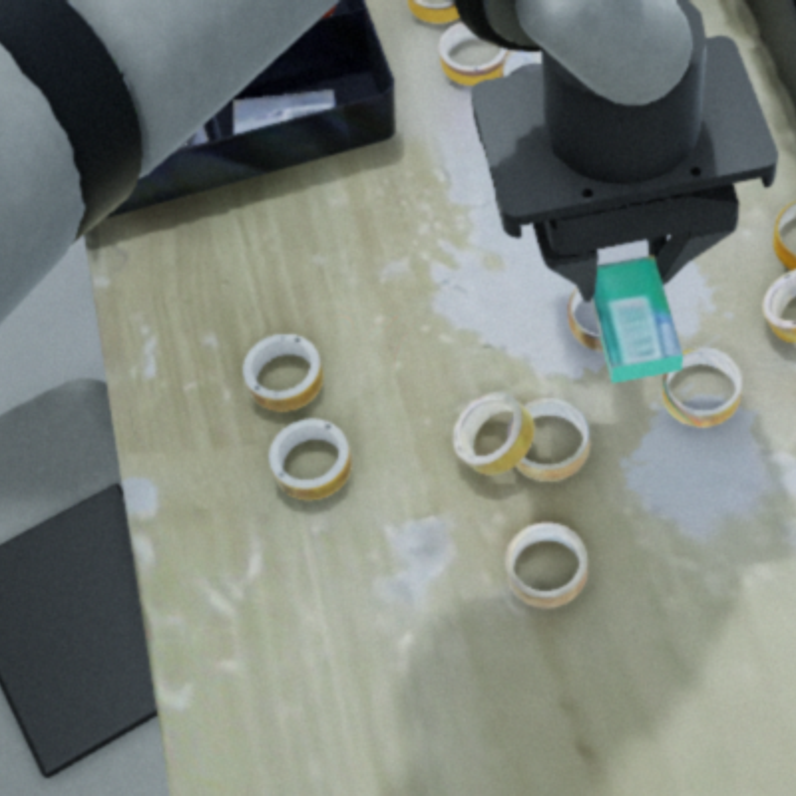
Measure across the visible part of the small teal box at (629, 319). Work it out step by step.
Actual size: about 3.1 cm
Endpoints: (597, 328), (670, 309)
Size in the image = sqrt((670 - 597)^2 + (328 - 309)^2) = 75 px
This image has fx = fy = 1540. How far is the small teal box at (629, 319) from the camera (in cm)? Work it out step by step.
Distance from the camera = focal length * actual size / size in the image = 1540 * 3.1 / 75 = 63.7 cm
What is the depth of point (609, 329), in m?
0.62
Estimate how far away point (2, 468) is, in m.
1.29
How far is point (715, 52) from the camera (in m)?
0.58
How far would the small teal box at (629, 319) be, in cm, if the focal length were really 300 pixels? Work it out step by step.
Distance from the camera = focal length * actual size / size in the image = 300 * 3.1 / 75 = 12.4 cm
